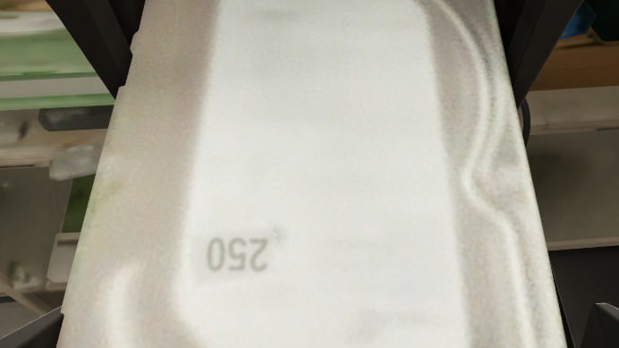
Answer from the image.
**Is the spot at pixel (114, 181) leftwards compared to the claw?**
Yes

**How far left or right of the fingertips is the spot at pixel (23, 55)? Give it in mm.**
left: 190

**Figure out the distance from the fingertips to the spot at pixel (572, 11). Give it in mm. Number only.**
80

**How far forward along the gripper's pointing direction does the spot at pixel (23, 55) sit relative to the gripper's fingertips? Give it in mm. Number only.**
240

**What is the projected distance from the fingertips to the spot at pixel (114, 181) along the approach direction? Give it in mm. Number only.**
17

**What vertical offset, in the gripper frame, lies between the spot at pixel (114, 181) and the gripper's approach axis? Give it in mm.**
up: 24

